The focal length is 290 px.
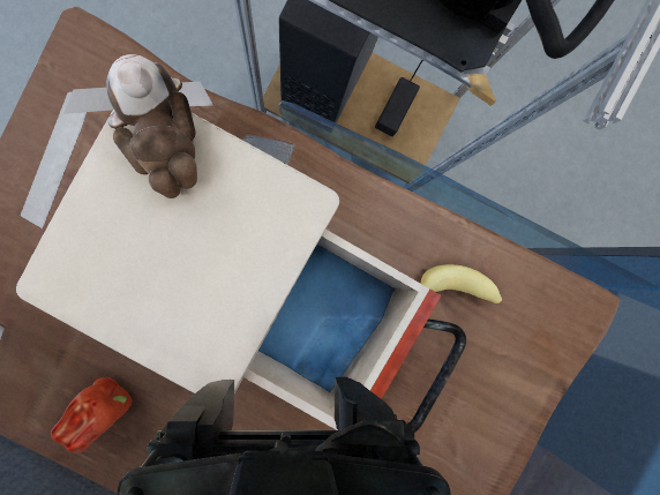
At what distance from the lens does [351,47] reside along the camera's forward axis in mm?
567

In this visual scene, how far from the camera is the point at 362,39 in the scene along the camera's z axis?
0.572 m

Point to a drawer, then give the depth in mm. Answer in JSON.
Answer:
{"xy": [399, 338], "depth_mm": 200}

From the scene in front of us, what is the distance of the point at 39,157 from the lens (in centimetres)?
24.4

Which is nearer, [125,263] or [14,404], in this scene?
[125,263]

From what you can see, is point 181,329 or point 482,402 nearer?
point 181,329

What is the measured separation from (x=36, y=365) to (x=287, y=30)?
2.117 feet

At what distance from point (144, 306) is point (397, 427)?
15.2cm

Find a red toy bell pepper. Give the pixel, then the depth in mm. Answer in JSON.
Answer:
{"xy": [96, 409], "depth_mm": 202}

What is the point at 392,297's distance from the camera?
23.7 cm

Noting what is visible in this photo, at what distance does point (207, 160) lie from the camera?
0.172 m

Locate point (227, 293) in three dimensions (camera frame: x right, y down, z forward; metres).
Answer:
(-0.065, 0.030, 0.168)

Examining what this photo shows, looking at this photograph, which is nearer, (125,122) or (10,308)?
(125,122)

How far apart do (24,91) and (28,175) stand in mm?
80

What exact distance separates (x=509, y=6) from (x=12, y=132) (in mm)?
454

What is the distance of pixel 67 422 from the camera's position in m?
0.199

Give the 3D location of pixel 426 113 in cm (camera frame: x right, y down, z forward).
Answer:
(25.1, -36.8, 91.3)

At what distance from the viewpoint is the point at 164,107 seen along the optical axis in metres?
0.148

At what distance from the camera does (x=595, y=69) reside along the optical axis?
395 mm

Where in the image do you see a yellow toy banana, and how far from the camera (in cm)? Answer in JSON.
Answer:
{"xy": [474, 283], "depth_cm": 28.1}
